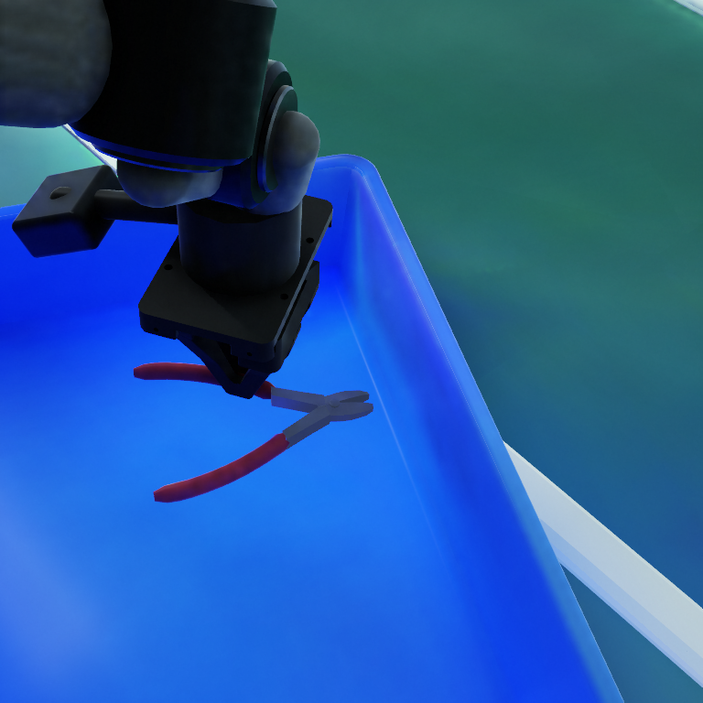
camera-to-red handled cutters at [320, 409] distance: 23.1 inches
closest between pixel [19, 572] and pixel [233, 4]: pixel [233, 4]
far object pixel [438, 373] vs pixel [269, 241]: pixel [438, 373]
